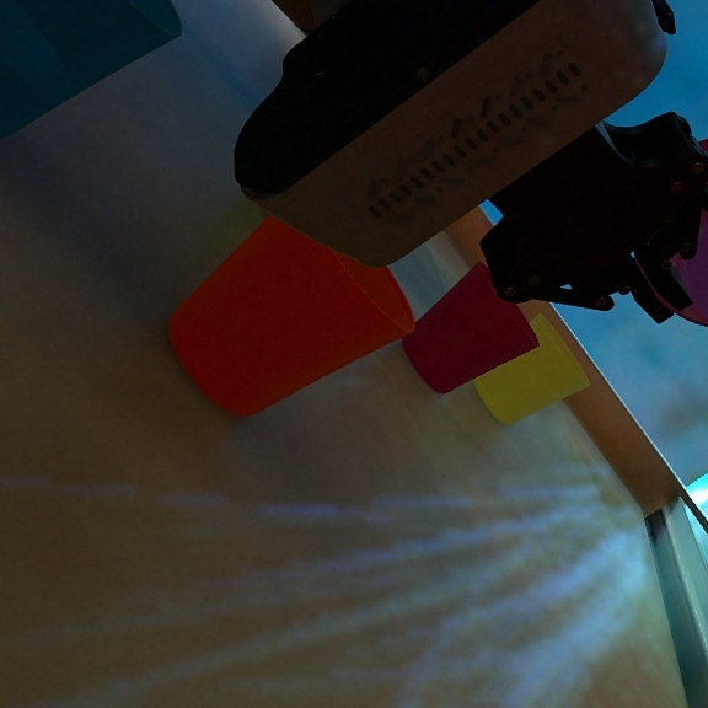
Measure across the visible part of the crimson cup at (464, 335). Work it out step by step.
Real size ≈ 6.3 cm
Edges: (437, 301), (491, 369)
Size in pixels = √((491 − 437)² + (369 − 301)²) = 87 px
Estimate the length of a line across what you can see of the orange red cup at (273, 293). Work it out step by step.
Real size ≈ 6.3 cm
Edges: (245, 239), (318, 379)
Size in pixels = √((318 − 245)² + (379 − 239)²) = 158 px
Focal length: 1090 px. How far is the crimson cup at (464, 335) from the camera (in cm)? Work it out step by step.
Depth = focal length × real size ÷ size in pixels = 1090 × 6.3 ÷ 87 = 78.9 cm
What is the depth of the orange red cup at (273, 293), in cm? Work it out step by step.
Depth = focal length × real size ÷ size in pixels = 1090 × 6.3 ÷ 158 = 43.5 cm
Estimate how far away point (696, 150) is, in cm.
36.8
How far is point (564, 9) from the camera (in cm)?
21.6
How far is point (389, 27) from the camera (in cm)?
23.7
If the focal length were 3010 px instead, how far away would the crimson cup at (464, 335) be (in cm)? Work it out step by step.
Depth = focal length × real size ÷ size in pixels = 3010 × 6.3 ÷ 87 = 218.0 cm
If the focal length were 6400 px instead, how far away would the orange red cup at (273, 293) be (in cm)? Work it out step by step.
Depth = focal length × real size ÷ size in pixels = 6400 × 6.3 ÷ 158 = 255.2 cm
